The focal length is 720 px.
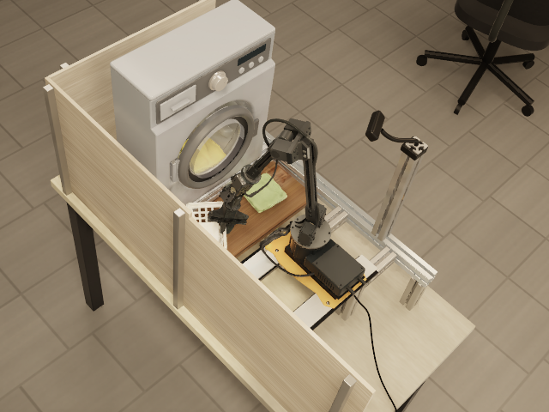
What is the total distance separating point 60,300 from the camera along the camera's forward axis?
2712 mm

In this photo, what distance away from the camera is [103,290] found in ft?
9.050

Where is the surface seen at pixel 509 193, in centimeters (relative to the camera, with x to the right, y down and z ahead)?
(107.7, -5.7, 329.4)

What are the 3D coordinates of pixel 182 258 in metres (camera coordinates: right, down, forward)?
(-0.223, 0.127, 1.740)

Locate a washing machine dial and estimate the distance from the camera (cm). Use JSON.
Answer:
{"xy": [217, 81], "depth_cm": 163.5}

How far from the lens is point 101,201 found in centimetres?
197.0

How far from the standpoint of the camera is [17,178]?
9.936 ft

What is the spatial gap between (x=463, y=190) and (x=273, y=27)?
5.976ft

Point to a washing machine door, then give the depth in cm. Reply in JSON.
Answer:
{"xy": [196, 160], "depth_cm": 178.9}

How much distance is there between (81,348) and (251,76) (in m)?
1.359

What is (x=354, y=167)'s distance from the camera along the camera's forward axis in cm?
328.1

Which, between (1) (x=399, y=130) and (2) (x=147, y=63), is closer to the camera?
(2) (x=147, y=63)

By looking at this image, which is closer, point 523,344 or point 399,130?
point 523,344

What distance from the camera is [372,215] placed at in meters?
3.125

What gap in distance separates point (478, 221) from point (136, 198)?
6.147 ft

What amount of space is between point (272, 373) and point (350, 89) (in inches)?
84.14

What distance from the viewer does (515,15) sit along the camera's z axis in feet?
10.357

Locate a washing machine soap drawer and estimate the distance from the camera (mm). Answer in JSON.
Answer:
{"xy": [172, 102], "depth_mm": 1582}

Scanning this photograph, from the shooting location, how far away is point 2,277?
274.2 cm

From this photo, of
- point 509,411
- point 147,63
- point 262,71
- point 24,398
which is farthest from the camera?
point 509,411
